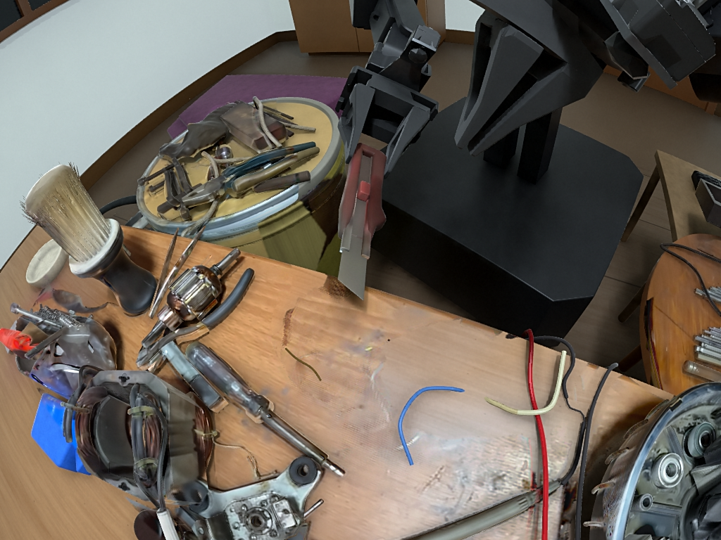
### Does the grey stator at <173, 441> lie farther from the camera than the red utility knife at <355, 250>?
no

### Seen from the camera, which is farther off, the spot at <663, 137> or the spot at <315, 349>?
spot at <663, 137>

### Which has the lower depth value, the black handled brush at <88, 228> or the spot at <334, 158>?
black handled brush at <88, 228>

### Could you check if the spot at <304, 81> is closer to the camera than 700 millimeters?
no

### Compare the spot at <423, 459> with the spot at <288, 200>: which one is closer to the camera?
spot at <423, 459>

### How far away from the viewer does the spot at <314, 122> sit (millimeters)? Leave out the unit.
602

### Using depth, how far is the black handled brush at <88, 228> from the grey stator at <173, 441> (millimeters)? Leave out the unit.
163

